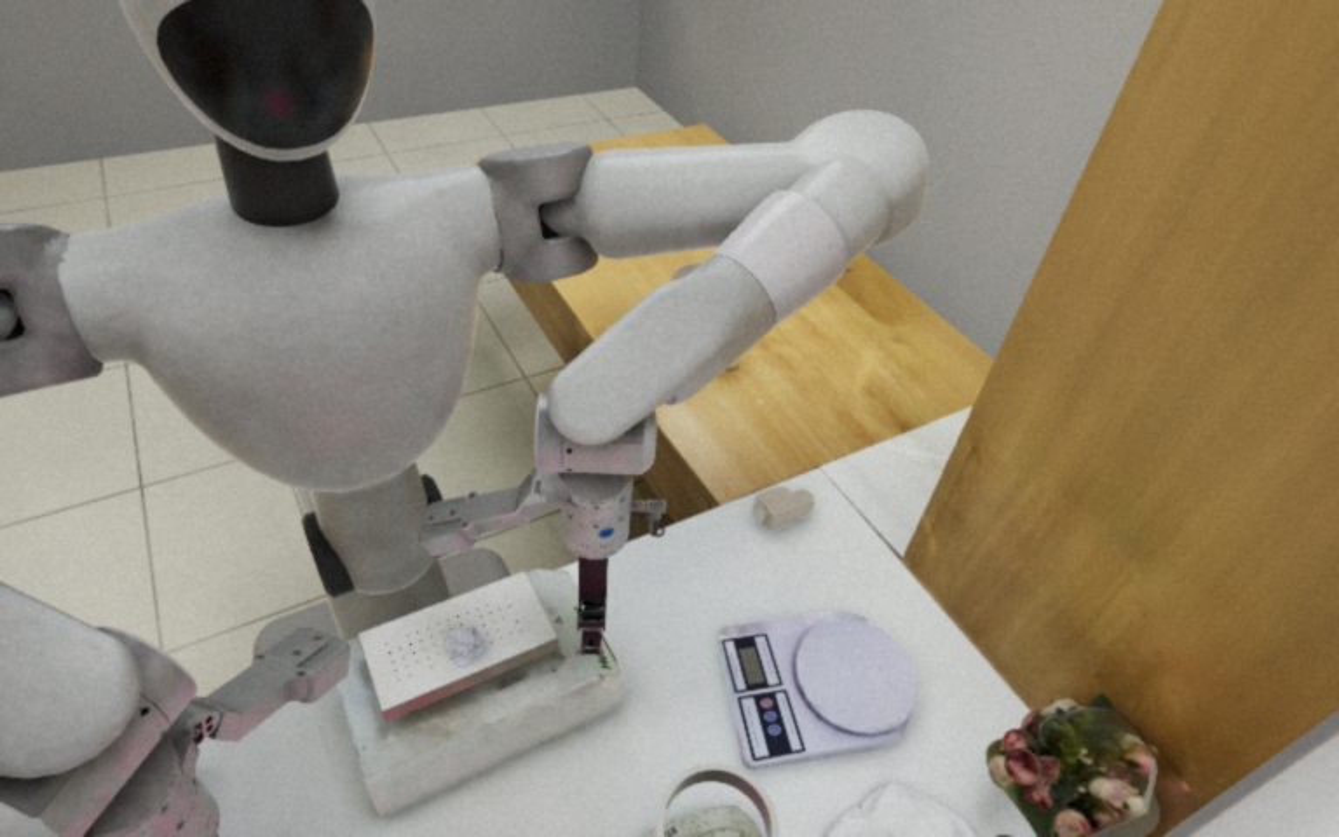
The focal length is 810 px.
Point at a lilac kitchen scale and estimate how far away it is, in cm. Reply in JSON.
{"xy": [802, 710], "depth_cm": 90.1}
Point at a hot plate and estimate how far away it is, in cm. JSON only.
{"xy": [523, 665], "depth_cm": 82.7}
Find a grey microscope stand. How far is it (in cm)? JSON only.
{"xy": [703, 820], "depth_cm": 80.9}
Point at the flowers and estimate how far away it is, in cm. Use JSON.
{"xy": [1111, 794], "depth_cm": 73.5}
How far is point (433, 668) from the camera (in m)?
0.762
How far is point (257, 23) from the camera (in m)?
0.456
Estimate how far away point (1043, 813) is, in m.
0.752
